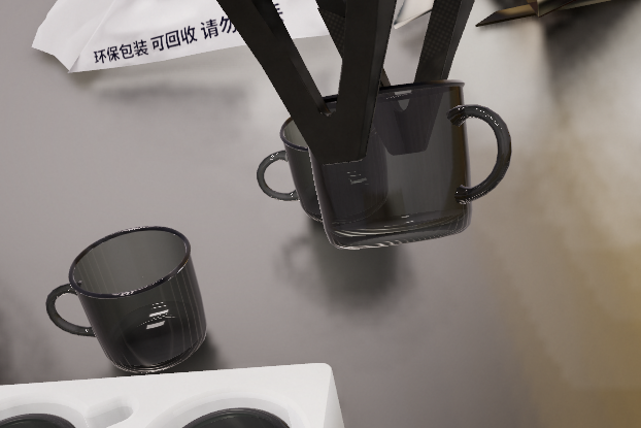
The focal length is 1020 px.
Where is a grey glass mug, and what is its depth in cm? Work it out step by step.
Pixel: (416, 120)
Opposite edges: (313, 178), (512, 145)
Size in the image = √((512 − 313)² + (178 − 145)²) = 202 px
Physical size ≈ 6.4 cm
Distance = focal length × physical size ÷ size in the image = 1020 × 6.4 ÷ 202 = 32.3 cm
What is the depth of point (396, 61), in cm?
70.5
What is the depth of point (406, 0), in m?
0.74
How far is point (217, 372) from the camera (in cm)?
36.6
